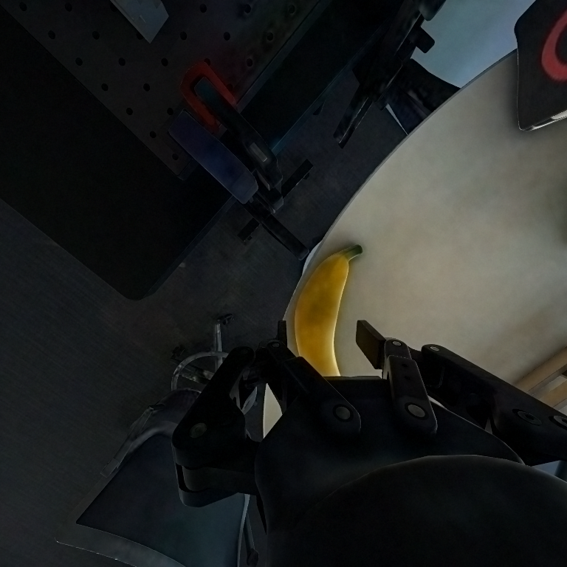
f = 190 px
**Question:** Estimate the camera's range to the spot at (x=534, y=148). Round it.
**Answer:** 18 cm

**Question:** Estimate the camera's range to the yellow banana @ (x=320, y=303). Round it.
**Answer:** 16 cm

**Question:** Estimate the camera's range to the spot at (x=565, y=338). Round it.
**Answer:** 22 cm

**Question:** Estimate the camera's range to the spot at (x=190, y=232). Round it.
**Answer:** 21 cm

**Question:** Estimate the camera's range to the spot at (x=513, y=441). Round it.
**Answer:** 7 cm

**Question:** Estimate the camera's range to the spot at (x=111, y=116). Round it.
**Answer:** 18 cm

